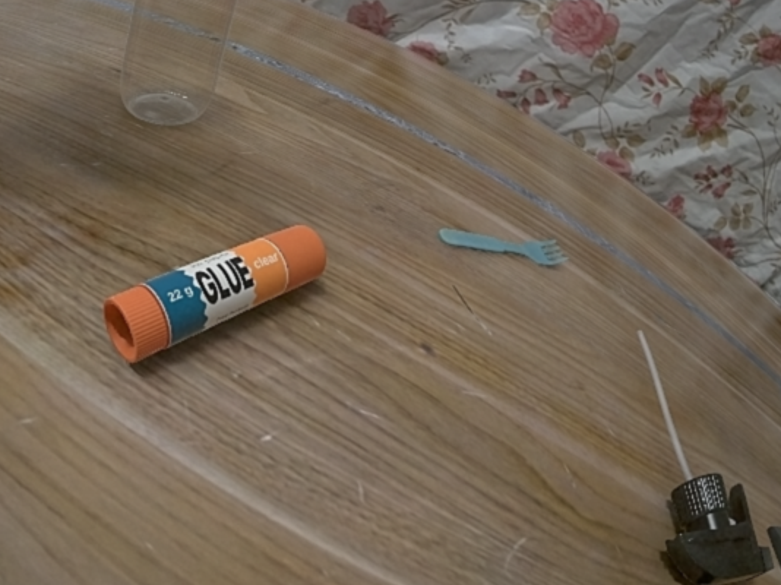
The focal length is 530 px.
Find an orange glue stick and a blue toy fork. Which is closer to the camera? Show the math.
Orange glue stick: at (176, 302), depth ≈ 18.7 cm
Blue toy fork: at (527, 250), depth ≈ 35.8 cm
Compare the depths: 18.7 < 35.8
Closer: orange glue stick
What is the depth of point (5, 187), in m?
0.227
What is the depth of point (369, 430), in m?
0.213
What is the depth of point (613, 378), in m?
0.301
